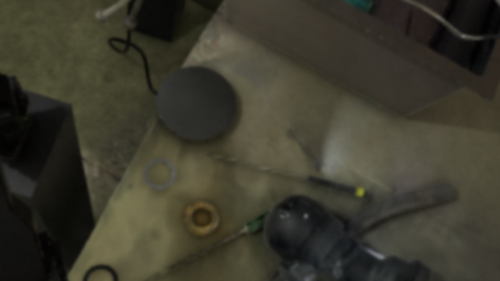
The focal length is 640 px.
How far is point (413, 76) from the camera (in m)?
0.862
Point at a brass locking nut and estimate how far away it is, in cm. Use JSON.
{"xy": [189, 222], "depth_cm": 85.1}
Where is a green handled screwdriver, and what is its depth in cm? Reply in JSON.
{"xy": [254, 224], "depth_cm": 86.4}
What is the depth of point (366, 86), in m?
0.950
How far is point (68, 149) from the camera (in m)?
0.972
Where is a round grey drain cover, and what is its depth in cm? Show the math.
Pixel: (194, 105)
Endpoints: (156, 103), (236, 103)
Size in pixels = 236 − 156 = 80 px
True size ≈ 11.3 cm
Distance from the camera = focal length × true size ÷ size in pixels = 640 × 11.3 ÷ 80 = 90.4 cm
